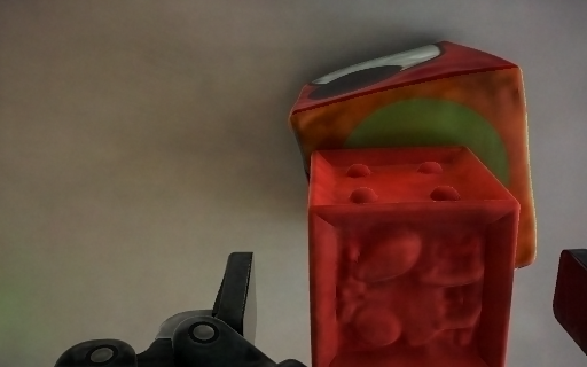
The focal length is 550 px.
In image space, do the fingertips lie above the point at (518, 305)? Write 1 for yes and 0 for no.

1

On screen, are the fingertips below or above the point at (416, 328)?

above

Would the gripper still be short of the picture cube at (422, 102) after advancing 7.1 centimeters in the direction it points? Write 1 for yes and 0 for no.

0

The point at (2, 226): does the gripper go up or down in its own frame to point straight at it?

down

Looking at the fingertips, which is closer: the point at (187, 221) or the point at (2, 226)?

the point at (187, 221)

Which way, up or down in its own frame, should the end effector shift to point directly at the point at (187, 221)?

down

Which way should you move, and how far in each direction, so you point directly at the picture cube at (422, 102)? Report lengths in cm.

1.2 centimeters right / 4.3 centimeters up

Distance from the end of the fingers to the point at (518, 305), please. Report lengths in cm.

approximately 16.7 centimeters

